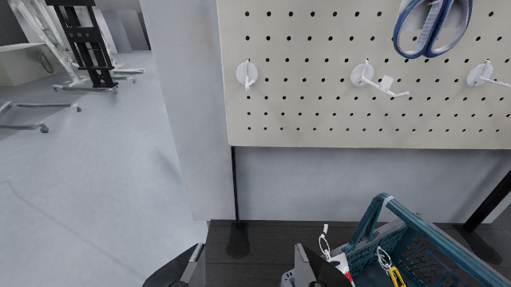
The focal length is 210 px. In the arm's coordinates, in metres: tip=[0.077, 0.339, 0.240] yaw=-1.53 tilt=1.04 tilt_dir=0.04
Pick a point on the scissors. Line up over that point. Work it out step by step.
Scissors: pixel (432, 17)
Where the gripper would land: below the image
Gap right in the image: about 0.172 m
Gap up in the image: about 0.153 m
Image right, in the arm's axes = (cos(yaw), sin(yaw)) = (cos(-1.53), sin(-1.53)) = (0.041, -0.999)
Image up, in the arm's axes = (-sin(yaw), cos(yaw)) = (0.999, 0.041)
Move = gap right * image right + gap up * image up = 0.172 * (0.041, -0.999) + 0.153 * (0.999, 0.041) = (0.160, -0.166) m
Goal = tip + move = (0.077, 0.339) + (0.160, -0.166) = (0.237, 0.173) m
Distance to move = sqrt(0.160^2 + (-0.166)^2) = 0.231 m
Already lined up (within 0.02 m)? 0.231 >= 0.02, so no
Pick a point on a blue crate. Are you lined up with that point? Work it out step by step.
Blue crate: pixel (390, 233)
Where the gripper would land: below the image
Gap right in the image: about 0.254 m
Gap up in the image: about 0.155 m
Image right, in the arm's axes = (cos(yaw), sin(yaw)) = (cos(-1.53), sin(-1.53)) = (0.041, -0.999)
Image up, in the arm's axes = (-sin(yaw), cos(yaw)) = (0.999, 0.041)
Move = gap right * image right + gap up * image up = 0.254 * (0.041, -0.999) + 0.155 * (0.999, 0.041) = (0.165, -0.247) m
Goal = tip + move = (0.077, 0.339) + (0.165, -0.247) = (0.242, 0.092) m
Distance to move = sqrt(0.165^2 + (-0.247)^2) = 0.297 m
Lined up (within 0.02 m)? 0.297 >= 0.02, so no
